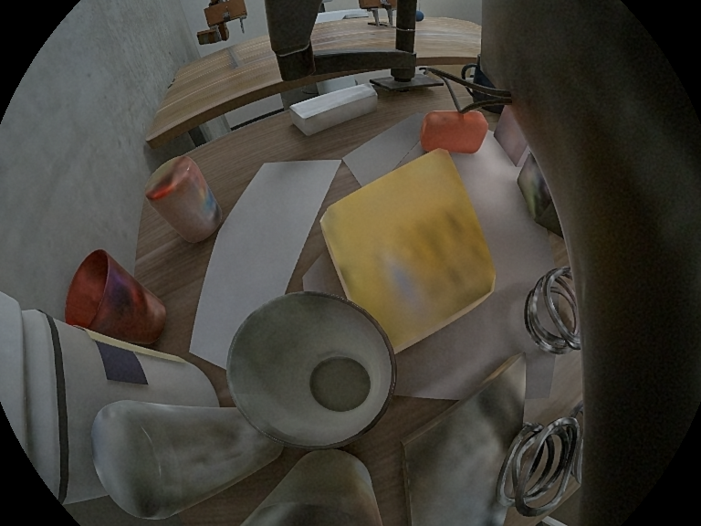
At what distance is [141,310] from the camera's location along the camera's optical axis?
191mm

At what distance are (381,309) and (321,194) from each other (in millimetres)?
179

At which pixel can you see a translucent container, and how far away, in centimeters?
(194, 458), 7.2 centimeters

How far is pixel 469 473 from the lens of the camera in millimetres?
136

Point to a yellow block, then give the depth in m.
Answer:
(399, 249), 0.211 m

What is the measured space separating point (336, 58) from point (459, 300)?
353 millimetres

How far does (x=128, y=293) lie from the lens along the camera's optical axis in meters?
0.173

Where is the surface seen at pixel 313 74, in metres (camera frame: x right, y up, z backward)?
(-0.051, 0.261, -0.291)

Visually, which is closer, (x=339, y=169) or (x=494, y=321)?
(x=494, y=321)

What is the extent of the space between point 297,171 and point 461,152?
0.785 ft

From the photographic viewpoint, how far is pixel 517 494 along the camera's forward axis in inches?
3.69

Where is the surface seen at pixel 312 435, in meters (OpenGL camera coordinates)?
(-0.017, -0.076, -0.096)

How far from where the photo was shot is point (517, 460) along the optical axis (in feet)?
0.380

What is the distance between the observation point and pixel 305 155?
354 mm

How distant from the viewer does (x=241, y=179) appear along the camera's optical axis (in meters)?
0.340

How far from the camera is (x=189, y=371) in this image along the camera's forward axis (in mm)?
187

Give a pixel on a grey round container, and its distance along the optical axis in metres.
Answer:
(308, 344), 0.161 metres

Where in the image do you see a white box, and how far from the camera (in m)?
[326,115], 0.365 m

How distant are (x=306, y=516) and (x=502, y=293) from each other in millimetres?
250

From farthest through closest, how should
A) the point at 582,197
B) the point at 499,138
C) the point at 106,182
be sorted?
the point at 499,138, the point at 106,182, the point at 582,197

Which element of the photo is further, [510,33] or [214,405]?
[214,405]
